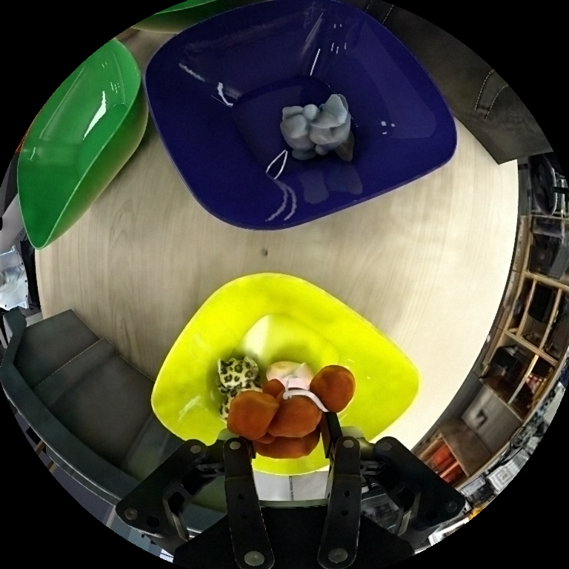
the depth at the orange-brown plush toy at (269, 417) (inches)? It's about 3.2 inches away.
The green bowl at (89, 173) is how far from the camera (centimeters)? 8.5 centimeters, roughly.
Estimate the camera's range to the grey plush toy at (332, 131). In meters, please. I'd estimate 0.115 meters.
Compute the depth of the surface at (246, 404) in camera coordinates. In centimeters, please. It's about 7.5 centimeters away.
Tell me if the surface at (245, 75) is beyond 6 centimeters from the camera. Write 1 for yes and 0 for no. 1
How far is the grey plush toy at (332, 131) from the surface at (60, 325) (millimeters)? 375 millimeters or so.
